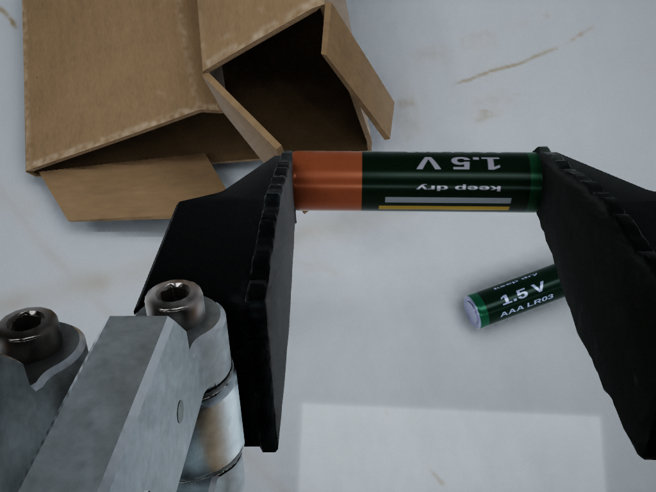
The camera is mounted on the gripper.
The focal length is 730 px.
The difference in camera distance, the point at (202, 99) minus the point at (341, 196), is 7.0 centimeters.
From where the picture was taken, the battery located at (416, 175) is about 12.2 centimeters away.
The z-distance from the camera to the point at (421, 332) is 21.5 centimeters.
Comparing the point at (291, 446) and the point at (602, 99), the smaller distance from the camera belongs to the point at (291, 446).
For the point at (243, 118) versus the point at (414, 160), closer to the camera is the point at (414, 160).
